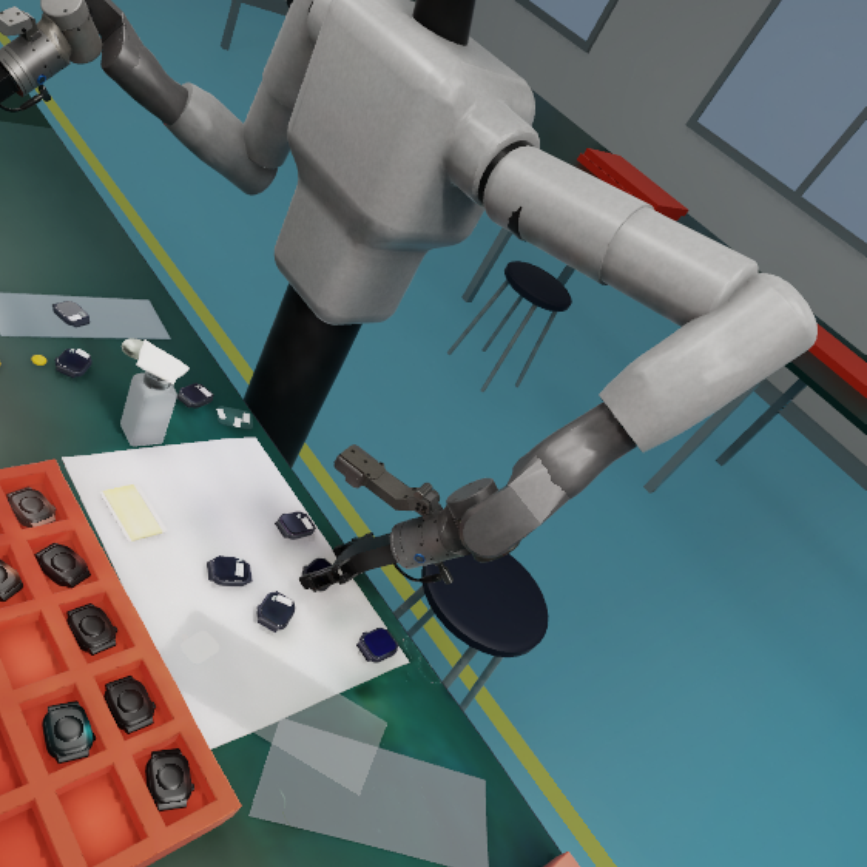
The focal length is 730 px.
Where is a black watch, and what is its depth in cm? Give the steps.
Pixel: (64, 725)
Endpoints: (61, 703), (75, 760)
Apparent size = sqrt((75 - 61)^2 + (760 - 703)^2) = 59 px
Real size: about 5.4 cm
Depth = focal length * real size / apparent size = 730 * 5.4 / 59 = 66.8 cm
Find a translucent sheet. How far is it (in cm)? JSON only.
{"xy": [298, 793], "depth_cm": 77.1}
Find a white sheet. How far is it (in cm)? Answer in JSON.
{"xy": [222, 509], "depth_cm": 99.5}
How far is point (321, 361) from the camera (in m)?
1.144
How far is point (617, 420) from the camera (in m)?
0.720
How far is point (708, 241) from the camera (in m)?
0.710
